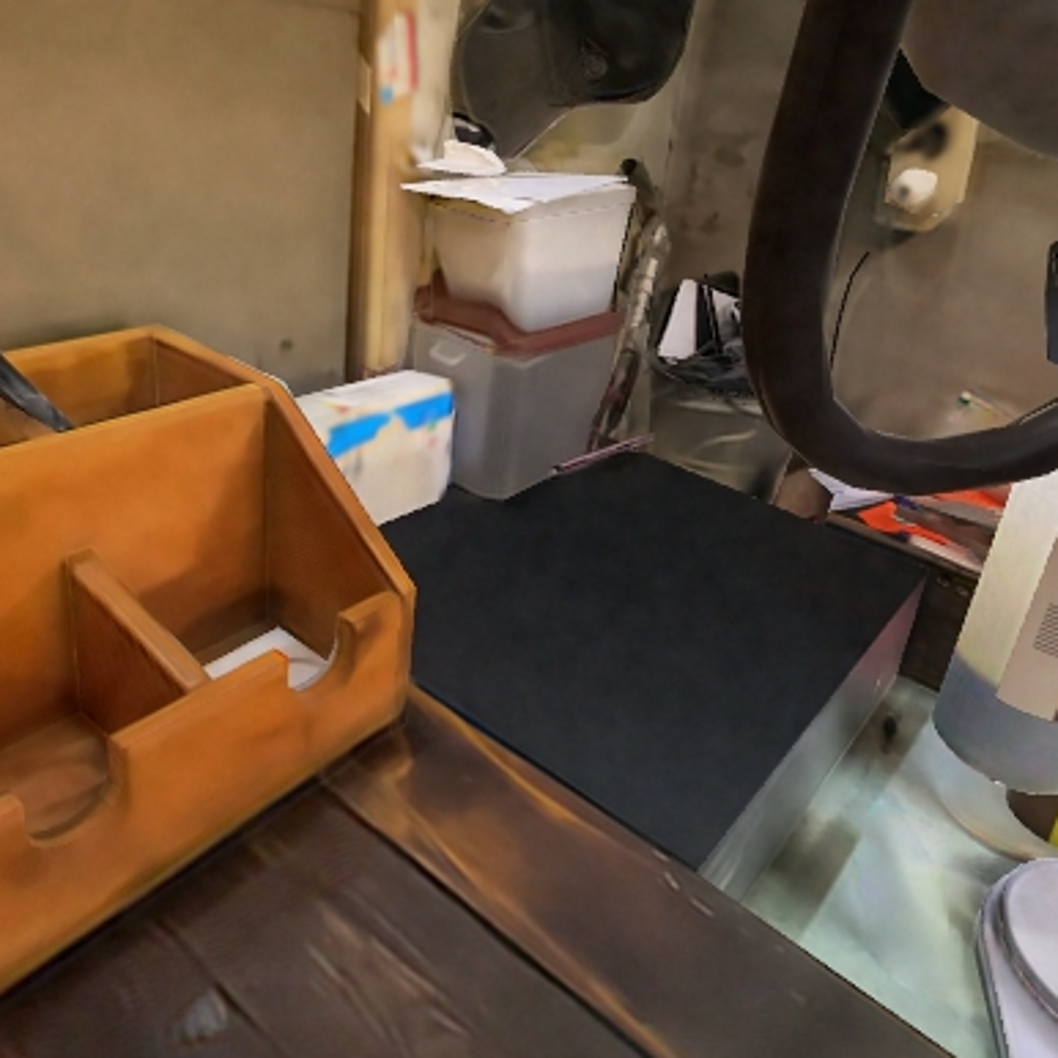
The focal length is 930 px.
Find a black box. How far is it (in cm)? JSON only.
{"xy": [757, 634], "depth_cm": 63.8}
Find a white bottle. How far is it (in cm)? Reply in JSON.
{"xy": [1001, 683], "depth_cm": 48.1}
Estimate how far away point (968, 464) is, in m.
0.312
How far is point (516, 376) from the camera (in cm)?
73.6
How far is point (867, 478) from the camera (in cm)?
30.3
